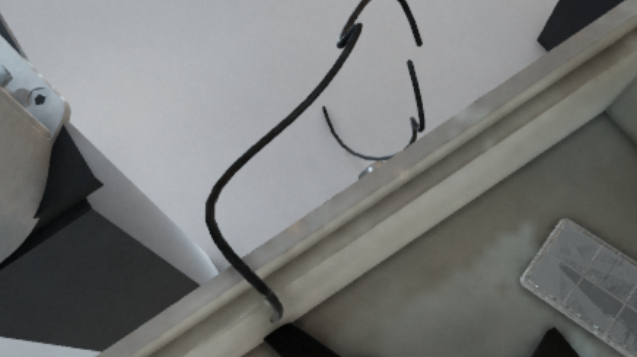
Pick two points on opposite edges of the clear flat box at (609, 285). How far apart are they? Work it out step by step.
Physical size ≈ 7.7 cm
Endpoints: (582, 326), (628, 258)
Size in the image = √((628 - 582)² + (326 - 258)²) = 82 px
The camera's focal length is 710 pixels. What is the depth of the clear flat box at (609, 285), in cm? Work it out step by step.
Depth = focal length × physical size / size in the image = 710 × 7.7 / 82 = 66.7 cm
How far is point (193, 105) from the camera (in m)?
1.47
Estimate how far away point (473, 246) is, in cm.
70.4
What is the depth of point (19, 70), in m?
0.50
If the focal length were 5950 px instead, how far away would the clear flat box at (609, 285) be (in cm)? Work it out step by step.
Depth = focal length × physical size / size in the image = 5950 × 7.7 / 82 = 558.7 cm
